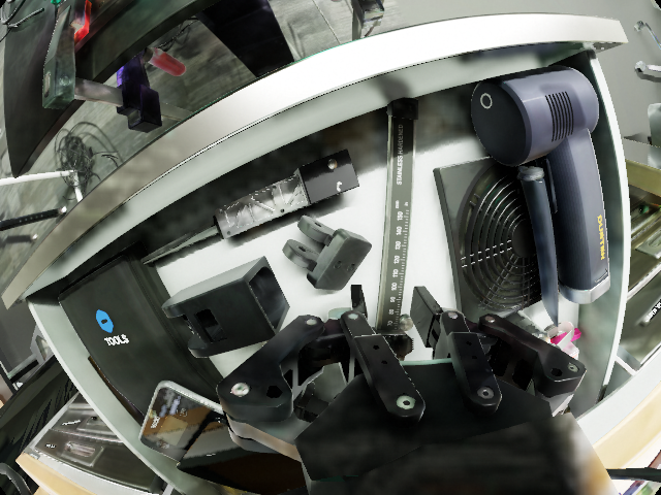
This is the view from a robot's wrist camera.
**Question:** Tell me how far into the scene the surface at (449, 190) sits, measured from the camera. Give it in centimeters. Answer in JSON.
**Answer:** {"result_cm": 16.6}

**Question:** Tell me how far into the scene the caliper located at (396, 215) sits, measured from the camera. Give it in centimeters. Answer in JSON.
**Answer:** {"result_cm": 17.7}

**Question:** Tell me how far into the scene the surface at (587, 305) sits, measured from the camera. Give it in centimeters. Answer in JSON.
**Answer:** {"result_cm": 18.4}

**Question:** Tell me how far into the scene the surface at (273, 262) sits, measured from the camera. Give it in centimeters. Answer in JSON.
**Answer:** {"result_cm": 19.6}

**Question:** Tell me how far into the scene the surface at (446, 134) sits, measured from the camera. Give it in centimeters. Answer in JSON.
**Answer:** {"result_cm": 16.8}

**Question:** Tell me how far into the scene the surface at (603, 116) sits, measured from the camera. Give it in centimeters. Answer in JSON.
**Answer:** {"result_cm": 10.7}

